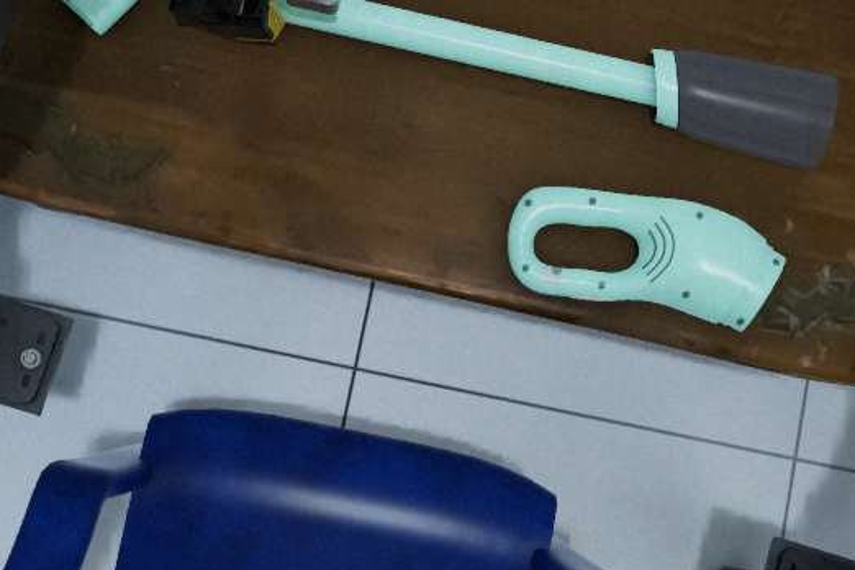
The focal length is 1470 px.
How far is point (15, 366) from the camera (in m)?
1.132
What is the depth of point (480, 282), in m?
1.214
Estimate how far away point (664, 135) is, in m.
1.251
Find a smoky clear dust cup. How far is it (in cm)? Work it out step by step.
Position in the image: (749, 95)
Edge pixels: (657, 89), (833, 125)
Size in the image = √((833 − 657)² + (125 − 89)²) = 180 px
Physical size ≈ 14.5 cm
Depth = focal length × physical size ÷ size in the image = 1470 × 14.5 ÷ 180 = 118.4 cm
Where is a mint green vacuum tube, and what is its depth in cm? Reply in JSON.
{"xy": [508, 58], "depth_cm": 120.0}
